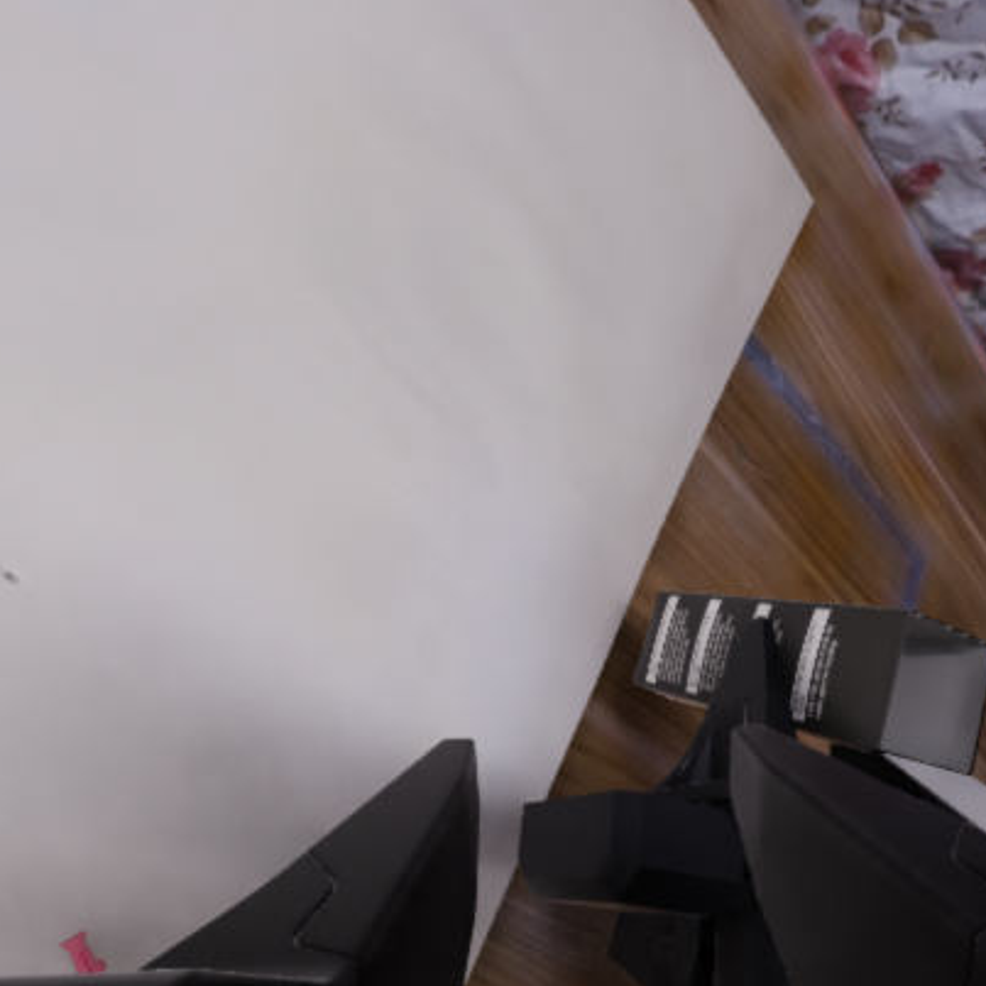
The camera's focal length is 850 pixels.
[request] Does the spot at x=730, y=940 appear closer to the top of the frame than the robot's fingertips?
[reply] No.
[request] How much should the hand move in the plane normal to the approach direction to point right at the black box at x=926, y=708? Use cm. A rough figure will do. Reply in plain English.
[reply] The alignment correction needed for the black box at x=926, y=708 in the gripper's own frame is 12 cm right and 7 cm down.
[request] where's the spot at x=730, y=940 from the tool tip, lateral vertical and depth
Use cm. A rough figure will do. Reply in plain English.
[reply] I'd say 5 cm right, 13 cm down and 12 cm forward.
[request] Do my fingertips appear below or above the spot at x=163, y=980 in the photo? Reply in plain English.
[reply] The fingertips appear above the spot at x=163, y=980 in the photo.
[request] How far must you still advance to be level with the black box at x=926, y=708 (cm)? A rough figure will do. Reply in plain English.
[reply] 16 cm along the approach axis.
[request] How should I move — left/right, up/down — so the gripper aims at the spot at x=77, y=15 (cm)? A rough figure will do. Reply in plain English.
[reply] That's 15 cm left and 14 cm up.
